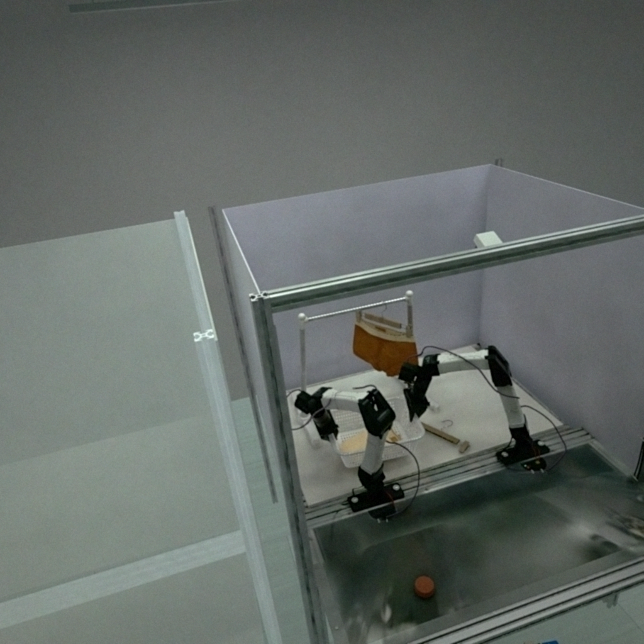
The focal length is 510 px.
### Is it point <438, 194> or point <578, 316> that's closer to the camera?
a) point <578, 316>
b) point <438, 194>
a) point <578, 316>

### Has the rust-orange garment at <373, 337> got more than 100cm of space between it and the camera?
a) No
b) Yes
b) Yes

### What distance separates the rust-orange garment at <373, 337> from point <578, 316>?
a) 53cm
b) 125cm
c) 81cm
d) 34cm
c) 81cm

